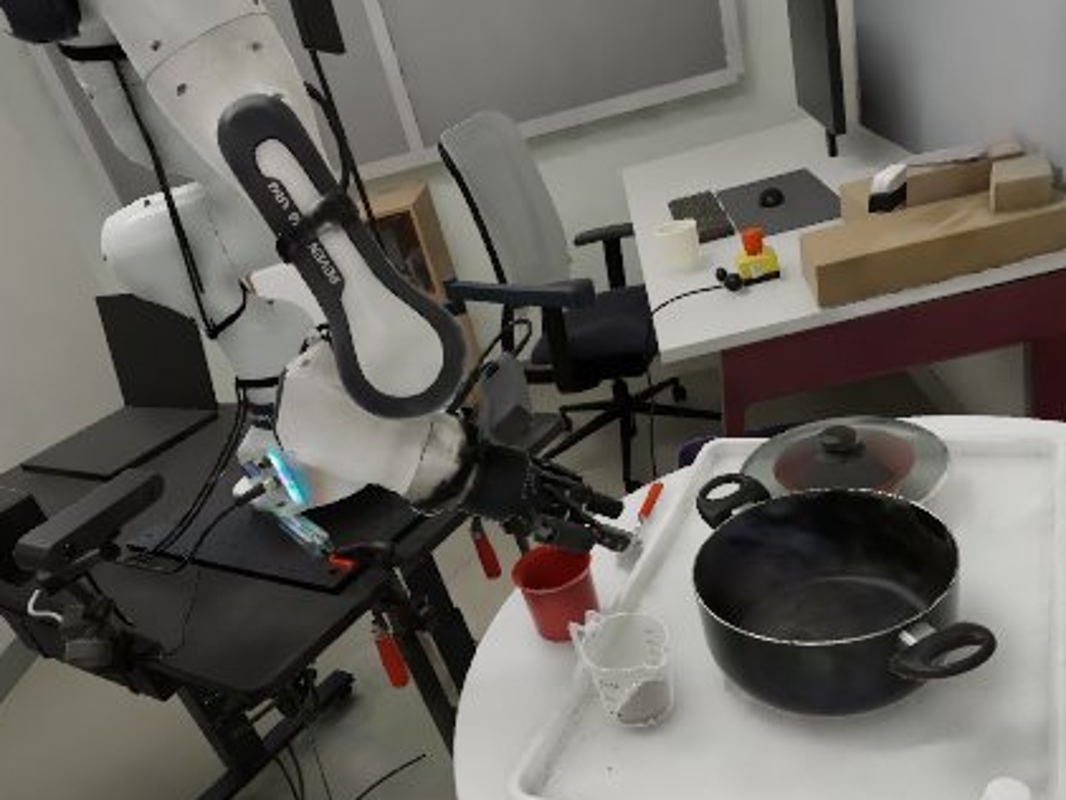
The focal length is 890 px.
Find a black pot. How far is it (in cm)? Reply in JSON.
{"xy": [776, 598], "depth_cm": 96.3}
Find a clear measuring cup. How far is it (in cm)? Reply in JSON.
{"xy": [629, 679], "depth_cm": 80.4}
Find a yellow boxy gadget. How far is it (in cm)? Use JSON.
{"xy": [763, 256], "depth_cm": 181.5}
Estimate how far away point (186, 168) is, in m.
0.896
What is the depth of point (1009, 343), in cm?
167.2
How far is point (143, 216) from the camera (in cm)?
95.1
